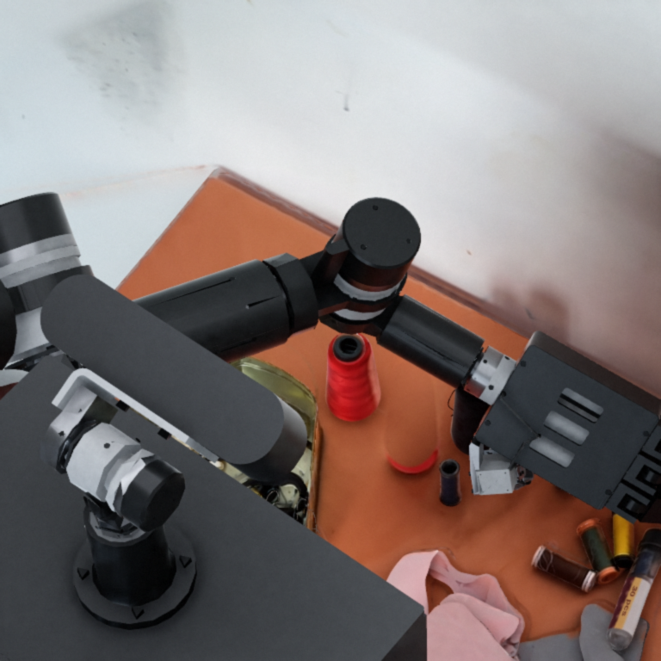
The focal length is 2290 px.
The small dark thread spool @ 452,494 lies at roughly 2.17 m from the camera.
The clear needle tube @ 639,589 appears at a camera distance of 2.10 m.
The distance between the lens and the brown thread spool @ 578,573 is 2.12 m.
